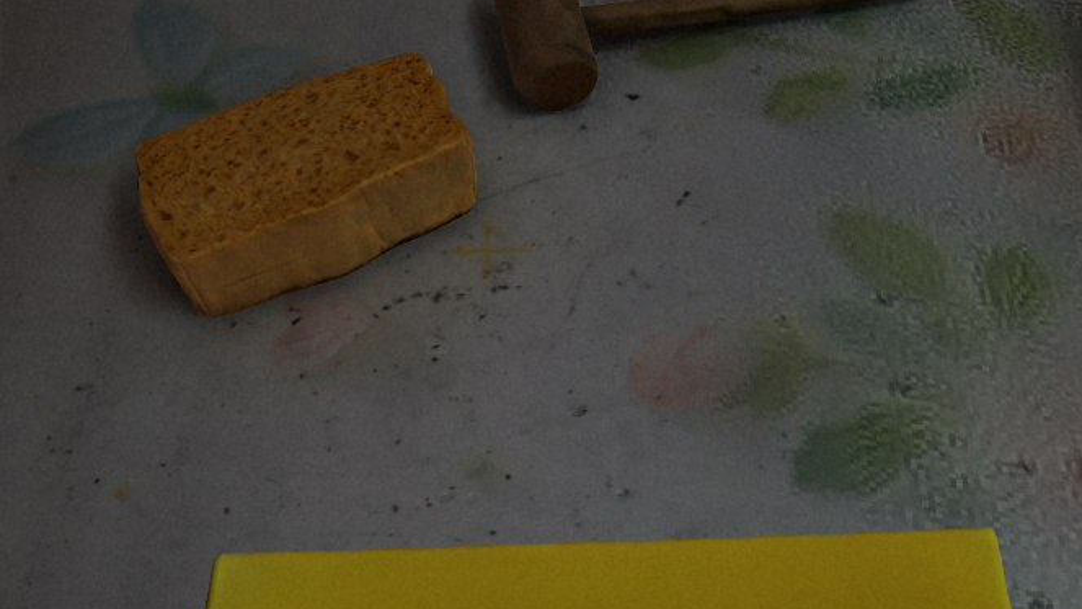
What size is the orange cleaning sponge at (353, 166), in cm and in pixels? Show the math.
Actual size ≈ 11.1 cm
Edges: (153, 239), (464, 127)
Size in the image = sqrt((464 - 153)^2 + (239 - 127)^2) = 331 px
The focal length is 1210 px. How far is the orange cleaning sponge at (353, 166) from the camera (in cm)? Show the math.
Distance from the camera = focal length * actual size / size in the image = 1210 * 11.1 / 331 = 40.6 cm
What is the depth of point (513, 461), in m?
0.39
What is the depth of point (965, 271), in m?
0.42
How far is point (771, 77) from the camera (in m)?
0.48
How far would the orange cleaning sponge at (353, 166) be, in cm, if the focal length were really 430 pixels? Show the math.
Distance from the camera = focal length * actual size / size in the image = 430 * 11.1 / 331 = 14.4 cm
